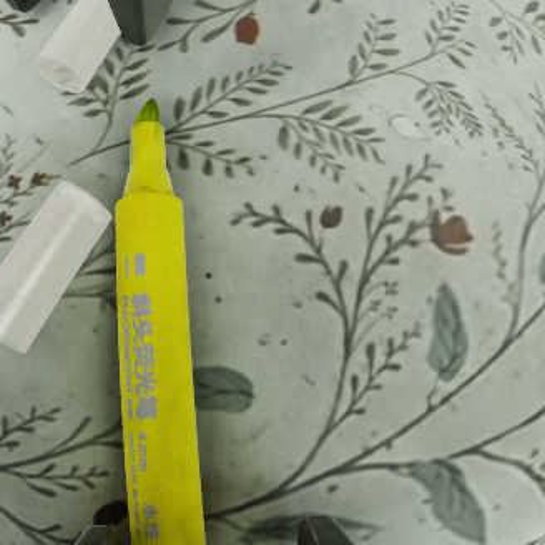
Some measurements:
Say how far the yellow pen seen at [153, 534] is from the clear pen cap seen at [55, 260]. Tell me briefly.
approx 2.3 in
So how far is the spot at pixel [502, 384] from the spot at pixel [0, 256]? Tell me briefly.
approx 5.1 in
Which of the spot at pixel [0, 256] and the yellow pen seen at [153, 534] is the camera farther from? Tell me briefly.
The spot at pixel [0, 256], by depth.
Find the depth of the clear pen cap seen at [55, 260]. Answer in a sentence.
It's roughly 4.1 in from the lens.
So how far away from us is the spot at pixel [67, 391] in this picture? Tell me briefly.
Roughly 4.4 in from the viewpoint.
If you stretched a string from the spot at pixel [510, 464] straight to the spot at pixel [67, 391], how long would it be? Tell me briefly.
Close to 4.3 in.
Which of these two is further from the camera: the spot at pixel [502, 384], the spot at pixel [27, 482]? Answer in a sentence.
The spot at pixel [502, 384] is further away.
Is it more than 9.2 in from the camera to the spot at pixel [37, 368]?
nope
